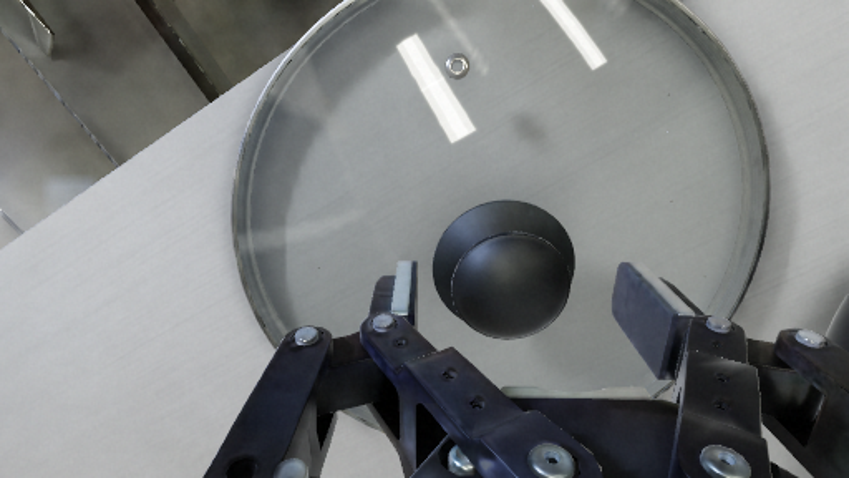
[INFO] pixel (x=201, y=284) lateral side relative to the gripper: Left
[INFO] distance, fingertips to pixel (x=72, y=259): 8.7 inches
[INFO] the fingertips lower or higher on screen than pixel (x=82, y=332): Higher
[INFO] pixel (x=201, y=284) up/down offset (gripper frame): 1.4 inches down
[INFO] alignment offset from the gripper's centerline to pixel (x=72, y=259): 8.3 inches left, 0.8 inches down
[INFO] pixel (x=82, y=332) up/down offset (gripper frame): 2.5 inches down
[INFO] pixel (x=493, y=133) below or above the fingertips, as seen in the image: Above
